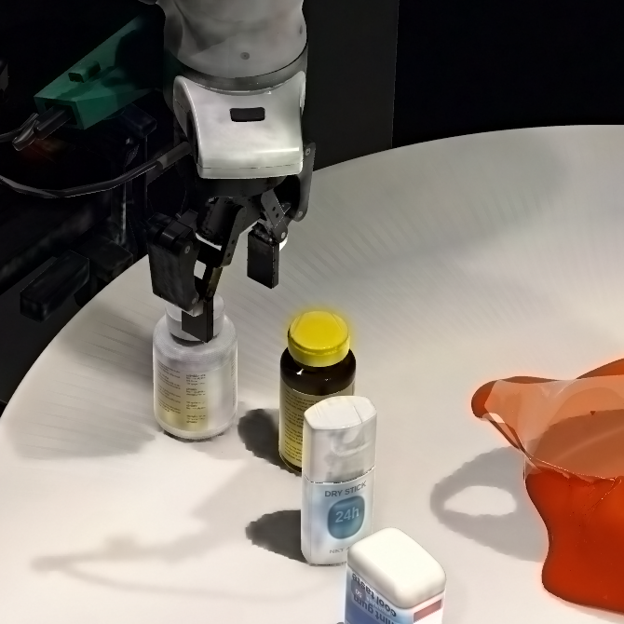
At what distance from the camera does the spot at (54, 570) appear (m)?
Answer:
2.39
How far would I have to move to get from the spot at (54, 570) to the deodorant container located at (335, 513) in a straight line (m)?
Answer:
0.19
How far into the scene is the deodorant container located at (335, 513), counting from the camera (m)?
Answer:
2.37
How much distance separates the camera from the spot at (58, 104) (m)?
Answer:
2.31
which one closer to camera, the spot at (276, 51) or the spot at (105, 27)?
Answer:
spot at (276, 51)
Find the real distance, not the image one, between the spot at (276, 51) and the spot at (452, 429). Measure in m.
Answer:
0.37
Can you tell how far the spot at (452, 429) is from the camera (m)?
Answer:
2.50
